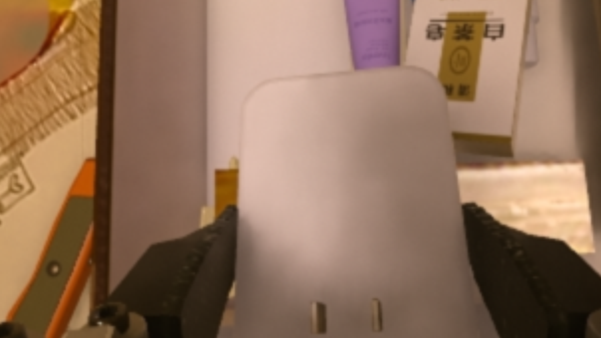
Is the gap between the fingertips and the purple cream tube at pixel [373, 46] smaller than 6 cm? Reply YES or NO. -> NO.
